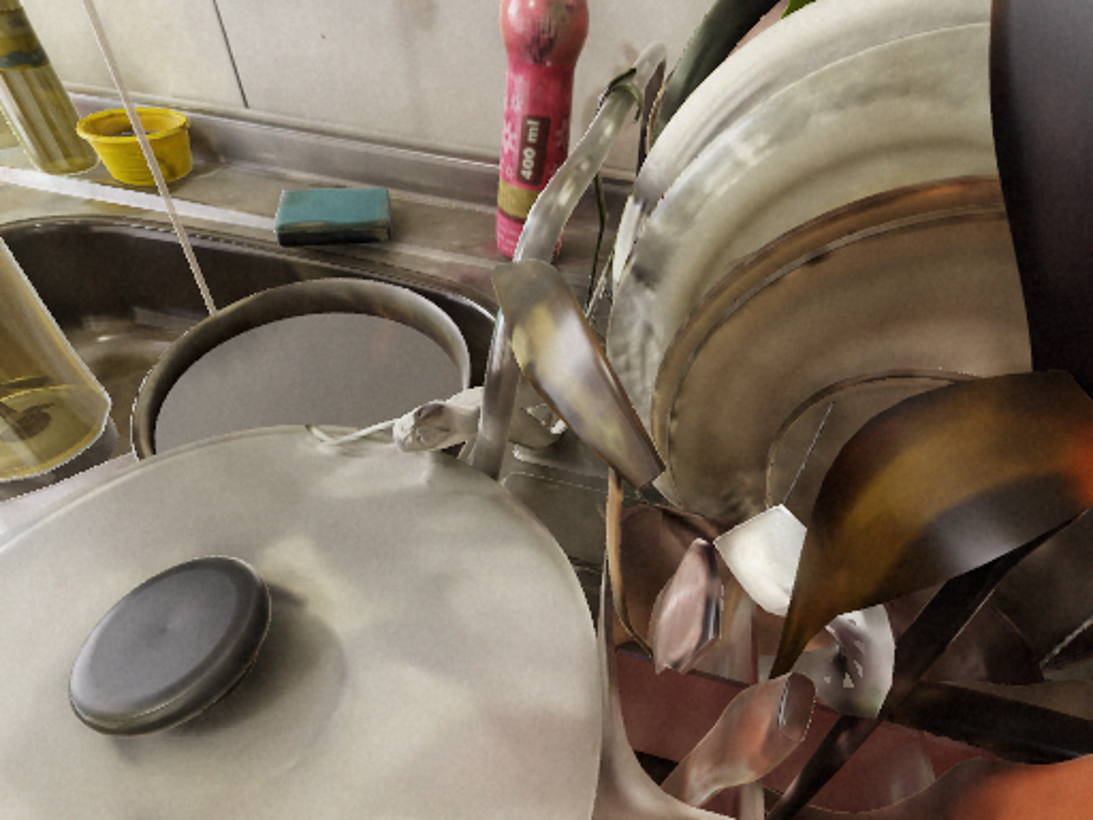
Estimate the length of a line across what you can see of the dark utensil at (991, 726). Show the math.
Real size ≈ 1.2 cm
Opposite edges: (986, 747), (999, 696)
Size in the image = √((999 - 986)² + (747 - 696)²) = 53 px
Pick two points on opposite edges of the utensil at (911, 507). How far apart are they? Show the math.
Real size ≈ 4.1 cm
Opposite edges: (865, 422), (950, 578)
Size in the image = √((950 - 865)² + (578 - 422)²) = 178 px
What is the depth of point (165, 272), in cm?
59.3
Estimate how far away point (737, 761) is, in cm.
14.1
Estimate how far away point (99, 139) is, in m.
0.542
